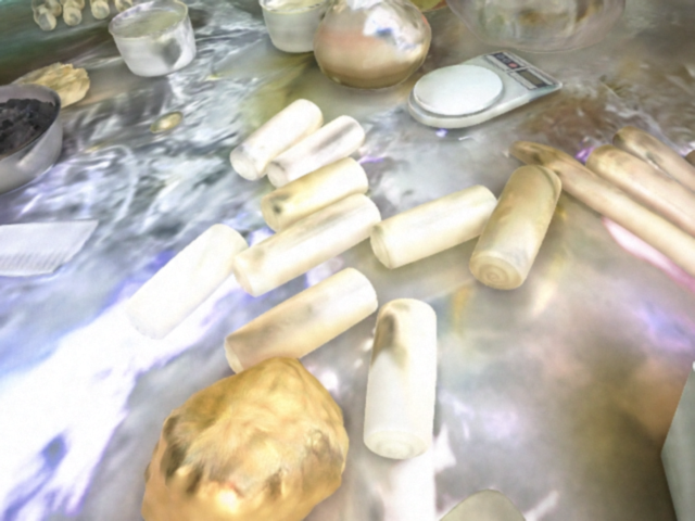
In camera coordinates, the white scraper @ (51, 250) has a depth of 971 millimetres.
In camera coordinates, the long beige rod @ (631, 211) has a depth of 822 millimetres.
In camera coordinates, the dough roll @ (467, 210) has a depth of 831 millimetres.
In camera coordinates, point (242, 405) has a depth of 623 millimetres.
